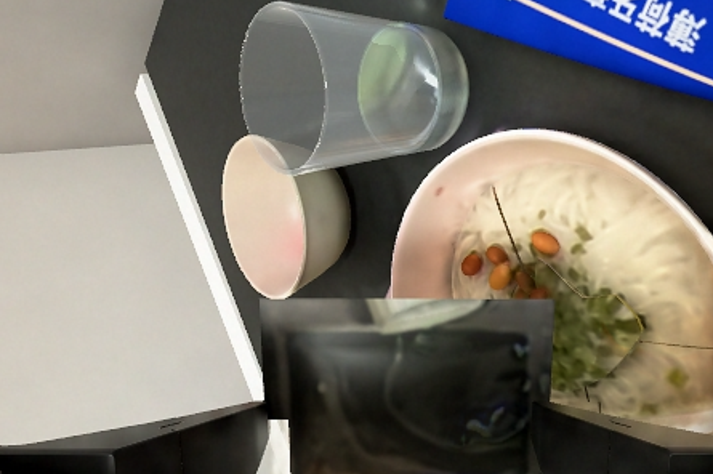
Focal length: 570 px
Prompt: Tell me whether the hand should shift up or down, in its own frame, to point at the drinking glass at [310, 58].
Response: Up.

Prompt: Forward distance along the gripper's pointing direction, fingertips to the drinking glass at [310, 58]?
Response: Approx. 0.145 m.

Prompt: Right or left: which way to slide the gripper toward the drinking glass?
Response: Left.

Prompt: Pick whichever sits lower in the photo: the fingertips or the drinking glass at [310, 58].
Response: The fingertips.

